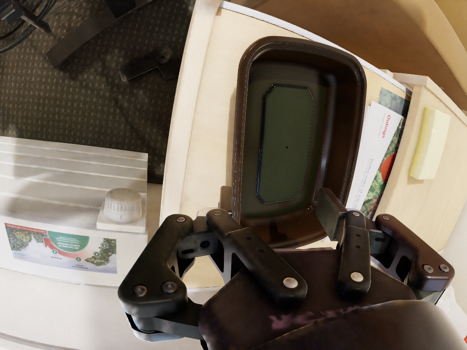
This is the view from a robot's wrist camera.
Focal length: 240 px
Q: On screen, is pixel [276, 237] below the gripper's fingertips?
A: Yes.
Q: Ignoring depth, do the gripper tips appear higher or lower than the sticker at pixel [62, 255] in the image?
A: Higher.
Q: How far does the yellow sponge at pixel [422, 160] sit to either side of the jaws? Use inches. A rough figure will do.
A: 10 inches right.
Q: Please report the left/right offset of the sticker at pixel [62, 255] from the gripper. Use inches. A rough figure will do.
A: 12 inches left.
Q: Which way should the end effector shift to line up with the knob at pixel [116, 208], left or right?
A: Left.
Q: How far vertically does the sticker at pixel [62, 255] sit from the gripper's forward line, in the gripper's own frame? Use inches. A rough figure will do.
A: 6 inches down.
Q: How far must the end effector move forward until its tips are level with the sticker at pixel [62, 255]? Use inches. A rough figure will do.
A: ~4 inches.
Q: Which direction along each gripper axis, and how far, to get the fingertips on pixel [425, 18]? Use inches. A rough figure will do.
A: 12 inches right, 9 inches up, 7 inches forward.
